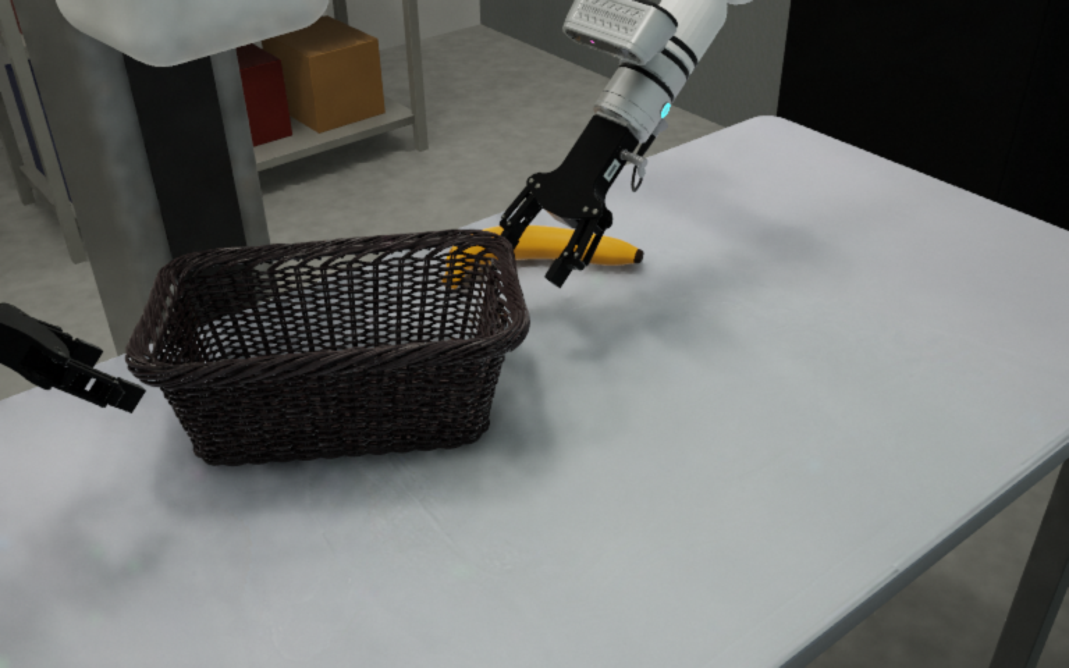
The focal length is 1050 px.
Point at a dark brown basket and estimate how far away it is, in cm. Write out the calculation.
Location: (263, 395)
Edge pixels: (128, 365), (527, 333)
Apparent span = √((527 - 128)² + (365 - 333)²) = 400 px
True span ≈ 28.3 cm
Distance = focal length · true span / apparent span = 1050 · 28.3 / 400 = 74.3 cm
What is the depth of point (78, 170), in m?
1.149
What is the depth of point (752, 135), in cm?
130.6
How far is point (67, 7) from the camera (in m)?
0.929
